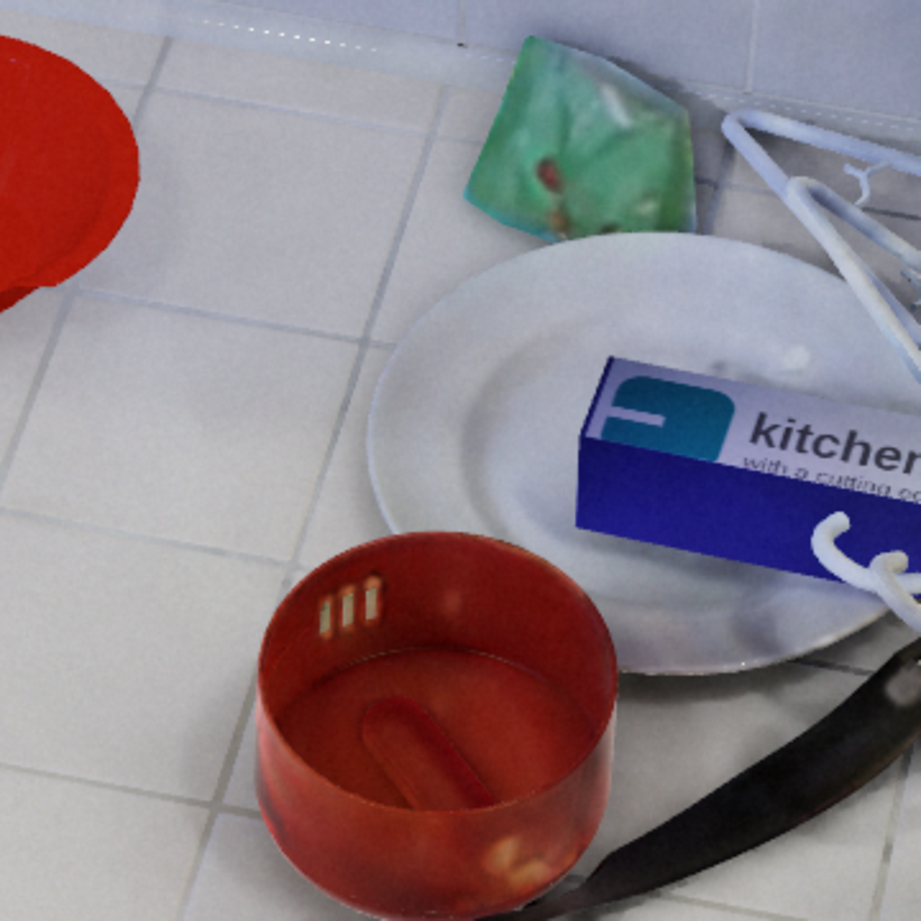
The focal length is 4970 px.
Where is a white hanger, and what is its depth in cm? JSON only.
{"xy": [860, 282], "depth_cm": 177.0}
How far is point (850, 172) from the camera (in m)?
1.85
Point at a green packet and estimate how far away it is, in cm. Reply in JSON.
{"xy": [589, 152], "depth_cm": 186.6}
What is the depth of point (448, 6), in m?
1.90
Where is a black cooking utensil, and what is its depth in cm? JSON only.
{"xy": [886, 722], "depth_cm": 168.0}
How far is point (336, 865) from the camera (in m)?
1.62
